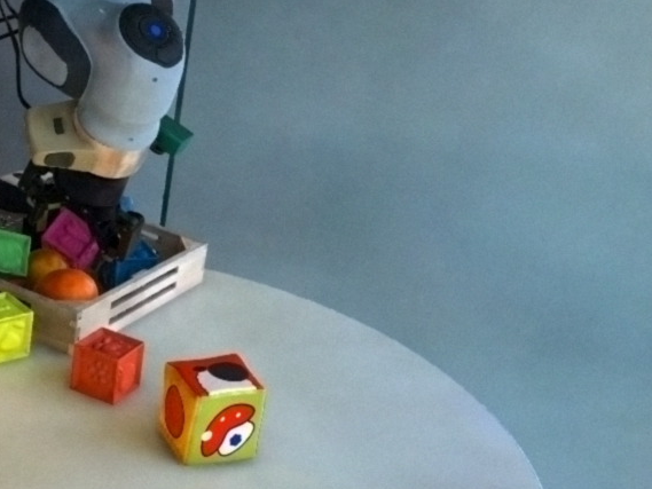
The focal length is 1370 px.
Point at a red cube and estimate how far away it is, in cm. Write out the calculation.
Location: (111, 365)
Opposite edges: (72, 361), (141, 370)
Size in the image = √((141 − 72)² + (370 − 361)²) = 70 px
Physical size ≈ 7.6 cm
Distance = focal length × physical size / size in the image = 1370 × 7.6 / 70 = 148.7 cm
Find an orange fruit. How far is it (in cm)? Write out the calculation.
Location: (68, 280)
Opposite edges: (35, 285), (94, 283)
Size in the image = √((94 − 35)² + (285 − 283)²) = 59 px
Physical size ≈ 6.5 cm
Distance = focal length × physical size / size in the image = 1370 × 6.5 / 59 = 150.9 cm
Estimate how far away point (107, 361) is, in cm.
140.4
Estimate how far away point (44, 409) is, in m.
1.388
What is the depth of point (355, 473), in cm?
136.6
